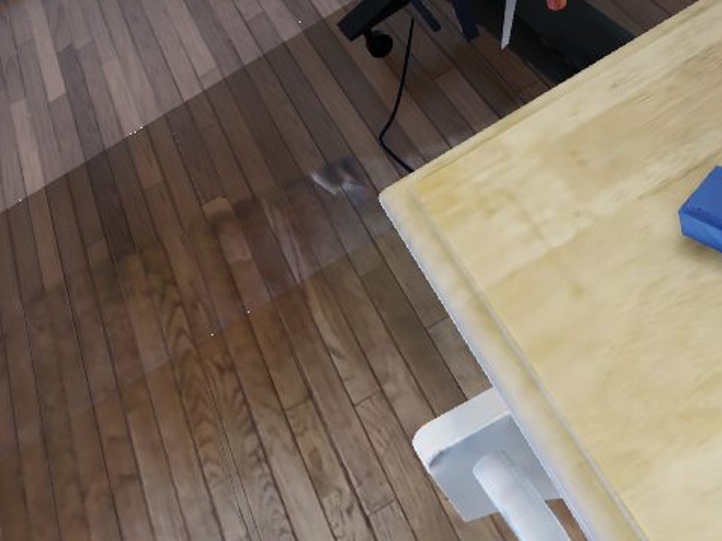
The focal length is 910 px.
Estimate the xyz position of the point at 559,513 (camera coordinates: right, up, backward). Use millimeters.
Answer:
(289, -353, -1318)

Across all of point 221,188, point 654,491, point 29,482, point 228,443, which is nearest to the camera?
point 654,491

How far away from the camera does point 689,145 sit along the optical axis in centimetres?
46.6

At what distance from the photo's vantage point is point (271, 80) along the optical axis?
2.175 meters

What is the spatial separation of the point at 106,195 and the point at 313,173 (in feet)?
1.806

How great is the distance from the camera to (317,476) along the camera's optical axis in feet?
4.941

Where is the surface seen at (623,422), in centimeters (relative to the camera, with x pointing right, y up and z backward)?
(11.5, -6.7, -39.5)

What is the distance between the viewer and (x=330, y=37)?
86.10 inches

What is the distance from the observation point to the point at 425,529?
1.383 m

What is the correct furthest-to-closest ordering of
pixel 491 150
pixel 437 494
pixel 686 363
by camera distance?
pixel 437 494 > pixel 491 150 > pixel 686 363

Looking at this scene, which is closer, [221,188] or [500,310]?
[500,310]

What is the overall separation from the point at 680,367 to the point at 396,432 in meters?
1.123

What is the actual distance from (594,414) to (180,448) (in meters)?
1.342

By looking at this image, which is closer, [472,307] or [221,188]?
[472,307]

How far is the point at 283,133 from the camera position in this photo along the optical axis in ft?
6.708

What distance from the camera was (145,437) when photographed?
1.693 m

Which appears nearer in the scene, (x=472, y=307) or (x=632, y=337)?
(x=632, y=337)

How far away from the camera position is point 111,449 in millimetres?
1708

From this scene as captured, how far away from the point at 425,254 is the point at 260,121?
5.445 ft

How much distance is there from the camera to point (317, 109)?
2047mm

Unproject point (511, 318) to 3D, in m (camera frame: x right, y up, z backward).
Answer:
(0.074, -0.024, -0.447)

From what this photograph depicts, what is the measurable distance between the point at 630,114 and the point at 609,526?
23.0cm

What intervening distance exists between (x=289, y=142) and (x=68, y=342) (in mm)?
635
